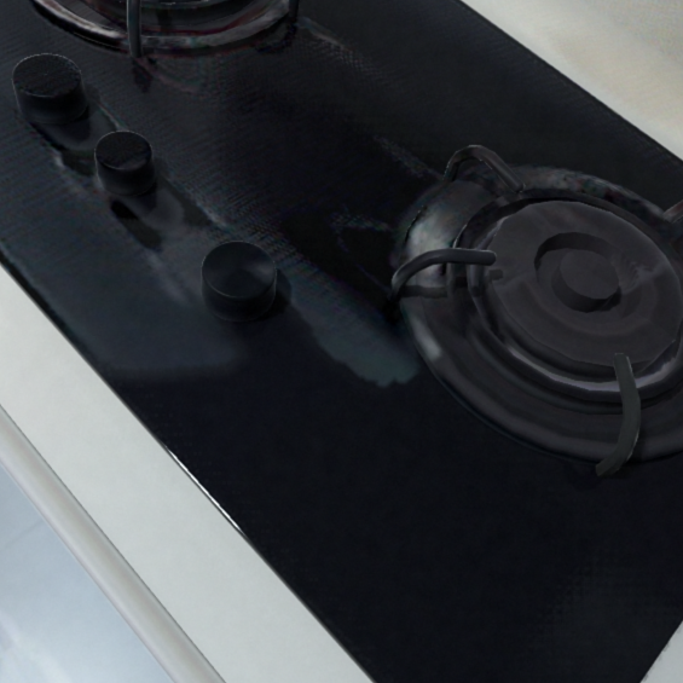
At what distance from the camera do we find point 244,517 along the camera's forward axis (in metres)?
0.34

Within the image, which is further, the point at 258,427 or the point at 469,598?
the point at 258,427

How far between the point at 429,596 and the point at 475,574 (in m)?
0.03

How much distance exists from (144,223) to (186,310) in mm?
66

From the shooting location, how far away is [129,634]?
1042mm

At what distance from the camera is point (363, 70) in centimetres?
52.6

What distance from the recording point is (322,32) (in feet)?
1.78

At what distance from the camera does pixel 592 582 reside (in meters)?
0.35

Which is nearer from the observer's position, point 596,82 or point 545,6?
point 596,82

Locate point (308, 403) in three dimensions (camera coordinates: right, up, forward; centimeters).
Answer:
(-1.7, -3.2, 38.0)

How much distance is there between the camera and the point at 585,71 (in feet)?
1.89

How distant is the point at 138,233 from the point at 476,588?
0.27 meters

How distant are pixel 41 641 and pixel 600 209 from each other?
96.0 centimetres

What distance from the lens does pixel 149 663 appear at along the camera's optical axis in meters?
1.03

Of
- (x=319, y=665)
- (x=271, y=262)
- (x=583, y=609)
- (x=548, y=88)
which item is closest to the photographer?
(x=319, y=665)

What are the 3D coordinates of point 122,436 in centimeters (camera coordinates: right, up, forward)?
(-11.0, -4.8, 36.2)

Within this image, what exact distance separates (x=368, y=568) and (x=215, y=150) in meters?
0.28

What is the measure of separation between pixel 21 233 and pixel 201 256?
0.10 meters

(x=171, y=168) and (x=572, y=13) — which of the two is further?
(x=572, y=13)

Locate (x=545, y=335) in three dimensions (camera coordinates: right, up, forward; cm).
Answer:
(11.2, 0.3, 39.7)

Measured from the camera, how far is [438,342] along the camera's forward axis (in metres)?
0.41

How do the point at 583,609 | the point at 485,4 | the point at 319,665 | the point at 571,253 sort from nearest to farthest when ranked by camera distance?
the point at 319,665, the point at 583,609, the point at 571,253, the point at 485,4

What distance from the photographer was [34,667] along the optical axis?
1.00 metres
